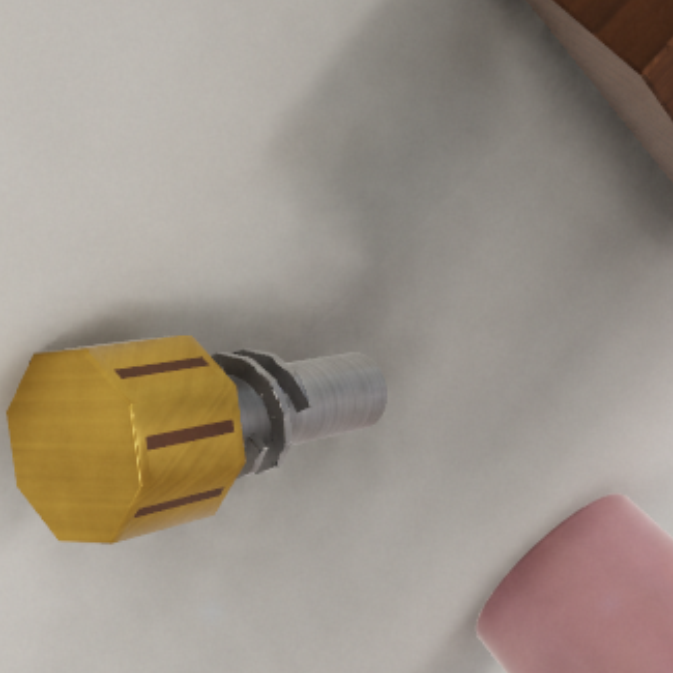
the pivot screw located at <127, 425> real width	20 mm
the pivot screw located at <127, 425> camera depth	135 mm
